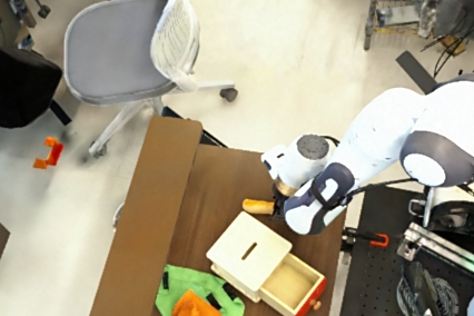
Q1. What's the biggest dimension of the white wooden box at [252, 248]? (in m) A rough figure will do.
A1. about 0.3m

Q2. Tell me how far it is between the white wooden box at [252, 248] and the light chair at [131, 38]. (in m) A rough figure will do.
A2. about 1.1m

